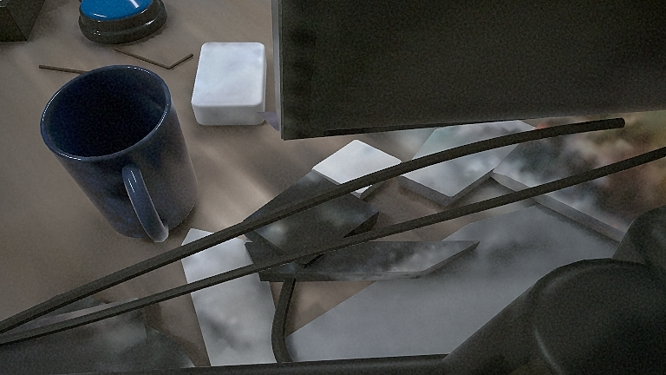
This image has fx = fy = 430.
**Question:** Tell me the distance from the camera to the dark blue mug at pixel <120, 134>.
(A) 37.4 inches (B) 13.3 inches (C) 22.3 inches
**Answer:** (B)

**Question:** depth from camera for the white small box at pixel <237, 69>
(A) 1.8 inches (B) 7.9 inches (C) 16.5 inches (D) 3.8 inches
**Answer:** (C)

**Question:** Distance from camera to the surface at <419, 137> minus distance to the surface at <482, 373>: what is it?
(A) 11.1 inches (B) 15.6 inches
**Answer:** (A)

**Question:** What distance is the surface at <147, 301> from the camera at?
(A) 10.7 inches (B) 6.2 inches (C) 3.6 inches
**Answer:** (A)

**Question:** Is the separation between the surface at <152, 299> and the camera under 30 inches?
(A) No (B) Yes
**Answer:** (B)

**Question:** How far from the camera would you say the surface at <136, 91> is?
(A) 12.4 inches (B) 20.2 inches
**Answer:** (A)

